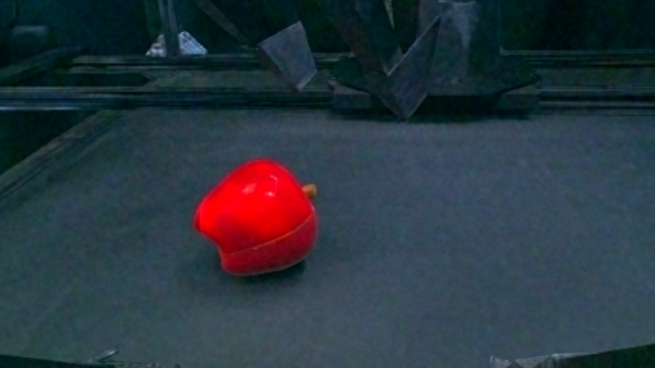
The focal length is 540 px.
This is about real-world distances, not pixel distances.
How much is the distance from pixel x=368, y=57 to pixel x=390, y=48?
0.8 cm
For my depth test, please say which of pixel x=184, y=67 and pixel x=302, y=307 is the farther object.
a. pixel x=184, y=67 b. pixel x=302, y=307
a
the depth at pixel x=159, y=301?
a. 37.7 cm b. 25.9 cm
b
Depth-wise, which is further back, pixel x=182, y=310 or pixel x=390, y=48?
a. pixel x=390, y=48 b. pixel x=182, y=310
b
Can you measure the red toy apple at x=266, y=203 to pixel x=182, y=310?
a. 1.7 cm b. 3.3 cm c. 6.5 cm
c
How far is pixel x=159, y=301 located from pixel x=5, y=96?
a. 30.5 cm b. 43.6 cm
b
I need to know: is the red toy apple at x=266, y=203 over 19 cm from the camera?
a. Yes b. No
a
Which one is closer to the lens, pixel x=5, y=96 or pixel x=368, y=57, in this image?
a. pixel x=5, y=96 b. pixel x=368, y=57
b
